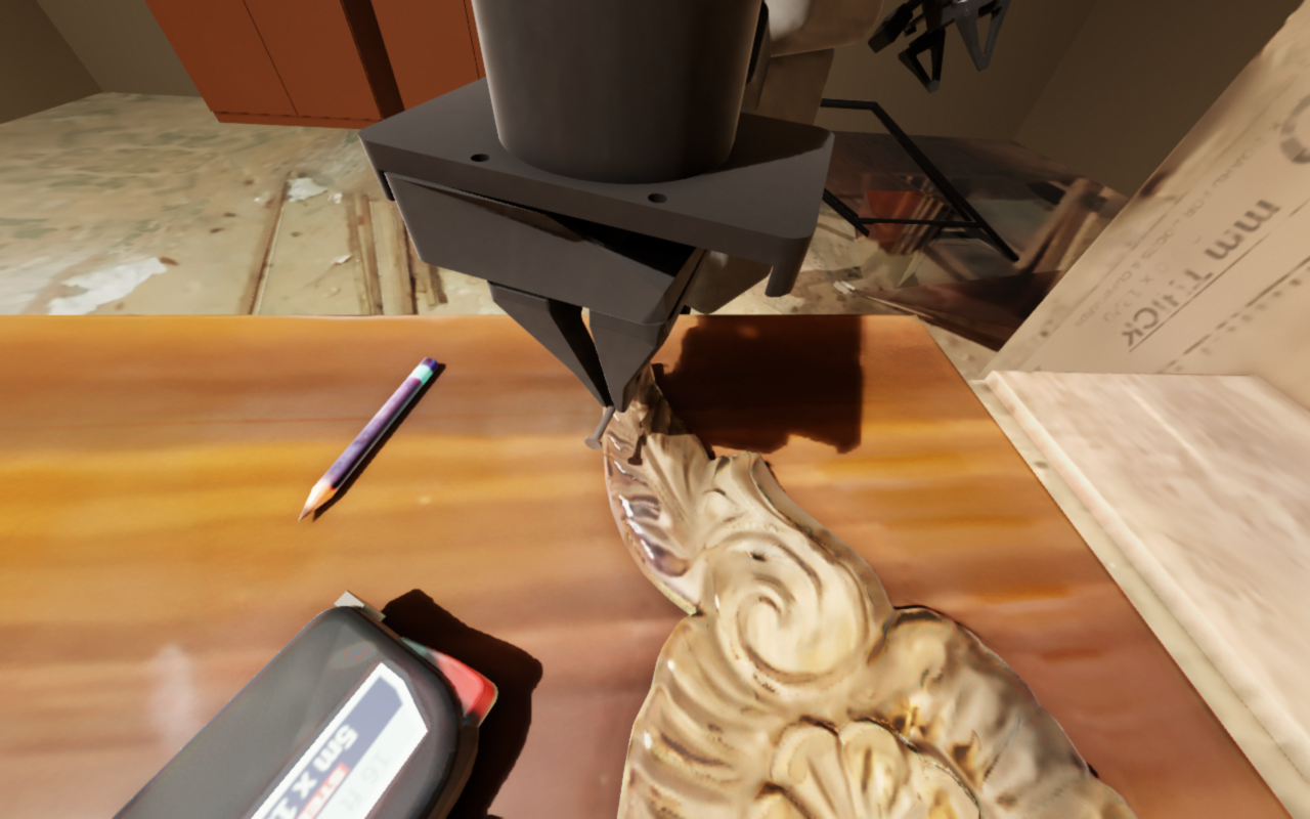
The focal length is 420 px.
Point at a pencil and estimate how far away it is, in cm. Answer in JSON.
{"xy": [349, 456], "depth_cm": 19.5}
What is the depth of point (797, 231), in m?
0.08
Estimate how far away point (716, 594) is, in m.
0.16
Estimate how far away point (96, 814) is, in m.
0.12
